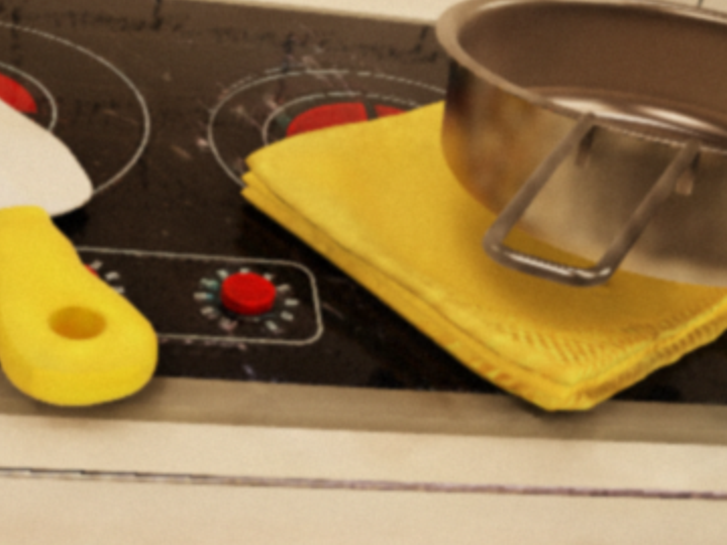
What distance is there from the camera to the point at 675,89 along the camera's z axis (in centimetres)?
28.6

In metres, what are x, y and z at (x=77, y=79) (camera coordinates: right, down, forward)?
(-0.077, -0.052, 0.320)

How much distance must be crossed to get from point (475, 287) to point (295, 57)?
0.406ft

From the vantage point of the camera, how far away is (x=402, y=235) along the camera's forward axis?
272mm

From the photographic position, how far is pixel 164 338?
23.9 centimetres

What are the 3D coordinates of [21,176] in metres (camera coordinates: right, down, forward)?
(-0.076, -0.021, 0.266)

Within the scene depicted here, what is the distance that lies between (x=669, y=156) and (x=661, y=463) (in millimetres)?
70

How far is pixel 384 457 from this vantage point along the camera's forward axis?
229 mm

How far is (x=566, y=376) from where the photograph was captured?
8.89 inches

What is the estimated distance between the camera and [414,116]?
0.31m

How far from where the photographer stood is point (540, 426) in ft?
0.79

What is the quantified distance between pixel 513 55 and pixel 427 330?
69mm

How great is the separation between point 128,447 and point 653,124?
0.15 meters

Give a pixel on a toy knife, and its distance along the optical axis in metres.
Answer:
(85, 336), 0.225 metres

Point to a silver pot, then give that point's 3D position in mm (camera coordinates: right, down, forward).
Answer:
[683,132], at (75, -33, 286)

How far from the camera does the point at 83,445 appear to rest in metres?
0.22
